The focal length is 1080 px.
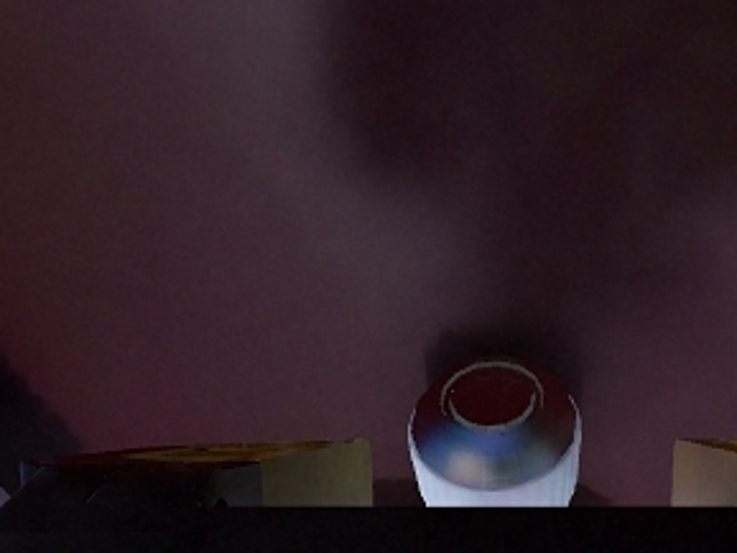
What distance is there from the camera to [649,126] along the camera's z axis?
0.721 feet

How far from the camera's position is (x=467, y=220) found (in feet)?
0.79

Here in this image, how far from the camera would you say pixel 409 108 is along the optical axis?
228 mm

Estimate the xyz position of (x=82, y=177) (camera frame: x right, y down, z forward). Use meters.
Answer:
(-0.063, -0.022, 0.254)

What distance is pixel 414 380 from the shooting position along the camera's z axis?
271 mm

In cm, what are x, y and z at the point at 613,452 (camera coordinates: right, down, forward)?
(6.3, 4.5, 27.2)

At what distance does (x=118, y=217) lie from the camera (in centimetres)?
25.9

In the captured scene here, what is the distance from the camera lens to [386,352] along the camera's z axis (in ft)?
0.88

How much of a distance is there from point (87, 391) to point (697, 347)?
0.15 meters

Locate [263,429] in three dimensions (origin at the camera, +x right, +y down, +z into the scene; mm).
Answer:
(-26, 40, 289)

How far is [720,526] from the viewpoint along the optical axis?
0.296 ft

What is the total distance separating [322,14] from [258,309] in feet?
0.26

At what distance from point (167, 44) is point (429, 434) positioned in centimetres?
9.9

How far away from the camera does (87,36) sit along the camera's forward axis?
0.768 ft

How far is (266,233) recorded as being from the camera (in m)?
0.25
